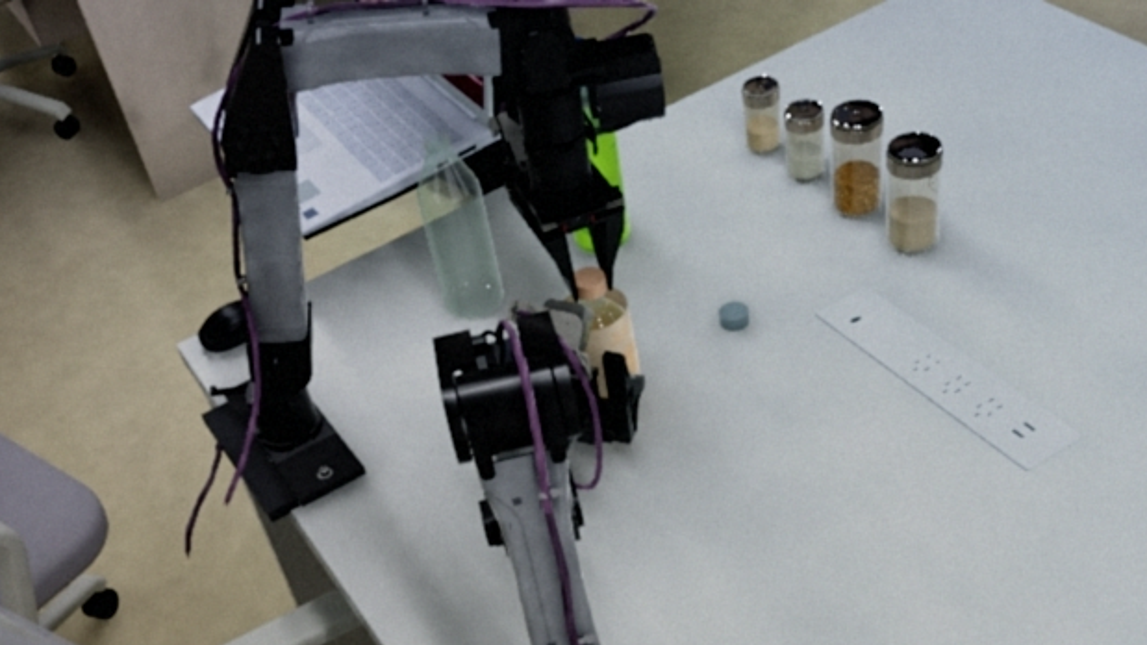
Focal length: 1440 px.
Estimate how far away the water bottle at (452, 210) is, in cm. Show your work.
Real size: about 21.4 cm
Endpoints: (433, 131), (479, 316)
Size in pixels = sqrt((479 - 433)^2 + (316 - 131)^2) = 191 px
Depth = focal length * real size / size in pixels = 1440 * 21.4 / 191 = 161.3 cm
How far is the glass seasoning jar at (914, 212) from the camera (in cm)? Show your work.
Real size: about 5.5 cm
Endpoints: (885, 212), (939, 212)
Size in pixels = 939 - 885 = 54 px
Depth = focal length * real size / size in pixels = 1440 * 5.5 / 54 = 146.7 cm
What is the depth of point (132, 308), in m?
3.036
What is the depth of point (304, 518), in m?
1.426
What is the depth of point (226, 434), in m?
1.518
